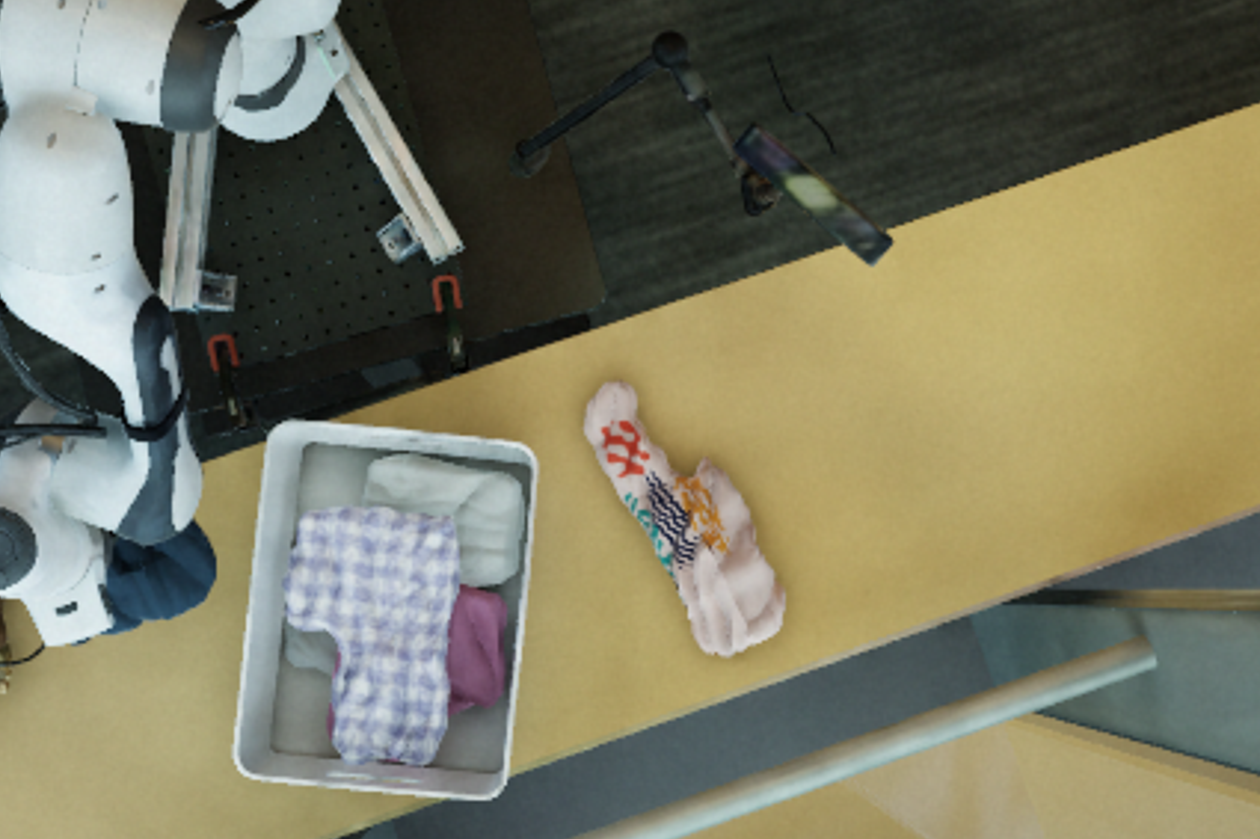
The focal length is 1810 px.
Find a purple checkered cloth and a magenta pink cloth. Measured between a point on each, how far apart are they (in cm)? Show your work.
Purple checkered cloth: pixel (348, 582), depth ~ 197.1 cm
Magenta pink cloth: pixel (481, 632), depth ~ 203.2 cm
Gap in the image plane ~ 15.2 cm
Depth gap = 203.2 - 197.1 = 6.1 cm
Total distance = sqrt(gap in the image plane**2 + depth gap**2) = sqrt(15.2**2 + 6.1**2) = 16.4 cm
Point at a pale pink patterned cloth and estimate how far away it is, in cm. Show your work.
Position in the image: (710, 570)
Opposite edges: (617, 382), (760, 642)
Apparent size = sqrt((760 - 617)**2 + (642 - 382)**2) = 297 px
Real size ~ 33.7 cm
Depth = focal length * real size / apparent size = 1810 * 33.7 / 297 = 205.4 cm
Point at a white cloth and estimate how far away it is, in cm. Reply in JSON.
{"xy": [455, 487], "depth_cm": 201.6}
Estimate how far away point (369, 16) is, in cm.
210.8
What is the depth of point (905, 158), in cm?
290.3
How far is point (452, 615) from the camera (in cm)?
201.0
